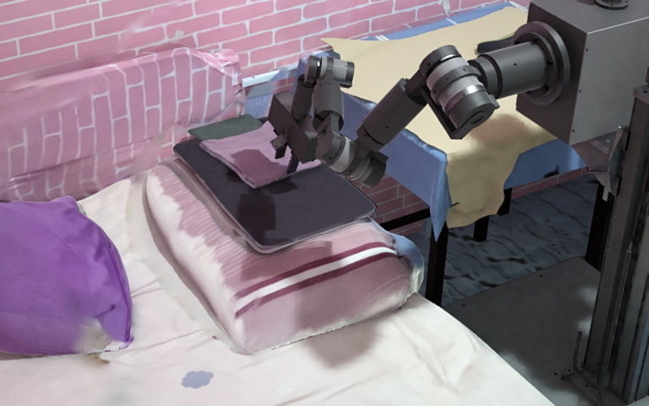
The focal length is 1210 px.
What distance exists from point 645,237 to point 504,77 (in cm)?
47.0

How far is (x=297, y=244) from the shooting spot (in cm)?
271.0

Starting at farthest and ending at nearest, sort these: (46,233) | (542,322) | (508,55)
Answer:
(542,322) → (46,233) → (508,55)

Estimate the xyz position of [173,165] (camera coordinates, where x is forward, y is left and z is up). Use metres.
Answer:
(2.973, 0.369, 0.092)

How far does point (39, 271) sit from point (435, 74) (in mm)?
969

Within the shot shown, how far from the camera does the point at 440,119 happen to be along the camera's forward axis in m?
2.327

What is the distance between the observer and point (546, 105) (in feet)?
8.147

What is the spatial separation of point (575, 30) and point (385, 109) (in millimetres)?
396

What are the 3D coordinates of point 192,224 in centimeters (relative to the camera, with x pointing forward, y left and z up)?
(280.9, 30.6, -5.0)

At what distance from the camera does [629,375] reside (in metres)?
2.644

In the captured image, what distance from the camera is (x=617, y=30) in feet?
7.754

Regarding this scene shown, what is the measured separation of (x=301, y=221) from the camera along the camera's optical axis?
2.760 metres

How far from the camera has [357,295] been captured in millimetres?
2644

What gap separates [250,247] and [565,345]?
79.0cm

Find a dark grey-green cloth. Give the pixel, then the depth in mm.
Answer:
(246, 119), 3136 mm

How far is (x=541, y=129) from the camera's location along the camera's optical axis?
283.4 cm

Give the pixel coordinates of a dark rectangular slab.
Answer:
[300,215]

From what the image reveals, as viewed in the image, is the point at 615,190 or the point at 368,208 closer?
the point at 615,190

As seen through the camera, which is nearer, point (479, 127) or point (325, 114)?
point (325, 114)
